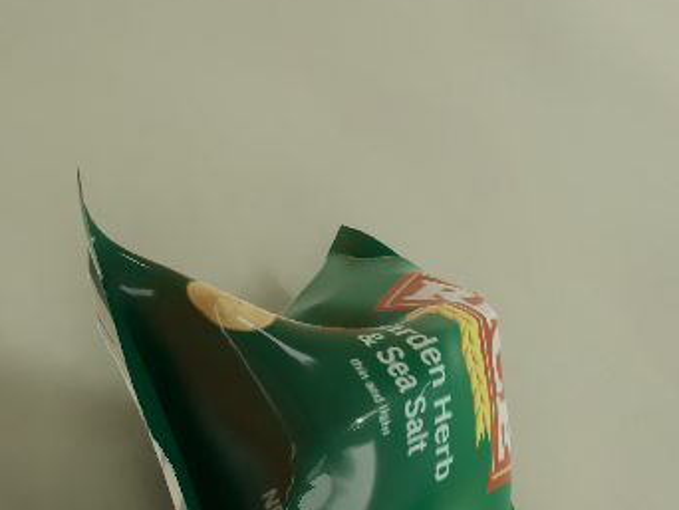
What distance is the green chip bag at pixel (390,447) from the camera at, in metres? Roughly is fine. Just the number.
0.15
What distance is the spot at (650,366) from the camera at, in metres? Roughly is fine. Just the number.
0.34
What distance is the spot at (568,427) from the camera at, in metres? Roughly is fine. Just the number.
0.29
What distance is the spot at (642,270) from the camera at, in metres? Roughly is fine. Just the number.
0.39
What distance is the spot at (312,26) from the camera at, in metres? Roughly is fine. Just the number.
0.40
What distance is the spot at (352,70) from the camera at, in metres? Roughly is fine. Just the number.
0.39
